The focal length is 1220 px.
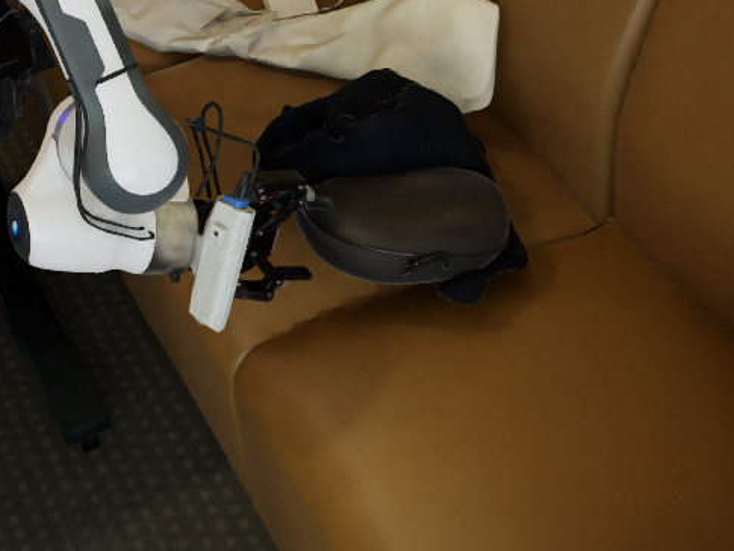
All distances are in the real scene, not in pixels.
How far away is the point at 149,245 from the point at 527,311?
1.485 ft

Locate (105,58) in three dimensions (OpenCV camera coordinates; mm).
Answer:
(-230, -191, 1062)

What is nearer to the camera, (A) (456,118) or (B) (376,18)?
(A) (456,118)

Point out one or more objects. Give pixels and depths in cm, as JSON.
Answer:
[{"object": "dark hard case", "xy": [465, 212], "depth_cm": 136.8}, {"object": "black cloth", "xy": [379, 112], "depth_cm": 143.8}]

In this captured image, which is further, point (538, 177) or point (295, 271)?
point (538, 177)

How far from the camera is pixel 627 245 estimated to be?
1.530 metres

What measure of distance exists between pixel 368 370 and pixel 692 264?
39.0 cm

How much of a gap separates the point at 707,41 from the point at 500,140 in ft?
1.379

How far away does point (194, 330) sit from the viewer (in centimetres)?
147.6

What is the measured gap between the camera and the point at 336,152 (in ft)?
4.662

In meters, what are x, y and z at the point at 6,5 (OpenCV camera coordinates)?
(-0.421, -0.316, 1.407)

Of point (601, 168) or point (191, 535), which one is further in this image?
point (191, 535)

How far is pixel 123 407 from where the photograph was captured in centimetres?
188.1

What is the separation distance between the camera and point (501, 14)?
1555mm

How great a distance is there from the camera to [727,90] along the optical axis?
125.4 cm

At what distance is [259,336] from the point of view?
141.2 cm

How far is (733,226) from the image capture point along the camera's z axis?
4.209 feet

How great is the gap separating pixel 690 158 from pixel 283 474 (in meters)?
0.552
